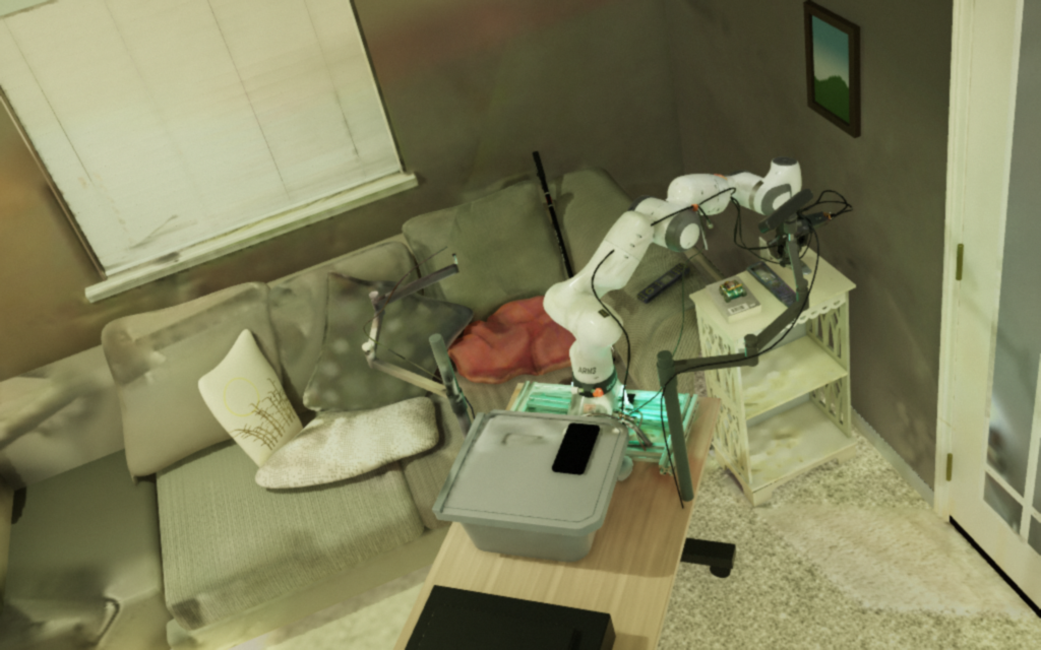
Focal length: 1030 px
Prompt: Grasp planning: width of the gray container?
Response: approx. 0.42 meters

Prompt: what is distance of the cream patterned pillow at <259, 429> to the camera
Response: approx. 3.43 meters

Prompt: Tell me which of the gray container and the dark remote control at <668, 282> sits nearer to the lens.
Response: the gray container

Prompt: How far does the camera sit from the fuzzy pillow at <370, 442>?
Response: approx. 3.39 meters

